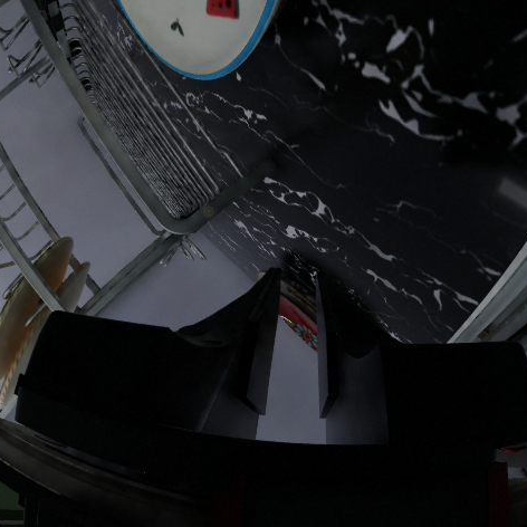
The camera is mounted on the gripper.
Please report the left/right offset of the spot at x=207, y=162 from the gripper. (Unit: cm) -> left 12.7
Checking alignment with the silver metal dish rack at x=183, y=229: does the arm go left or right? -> left
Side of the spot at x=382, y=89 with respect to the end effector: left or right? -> right
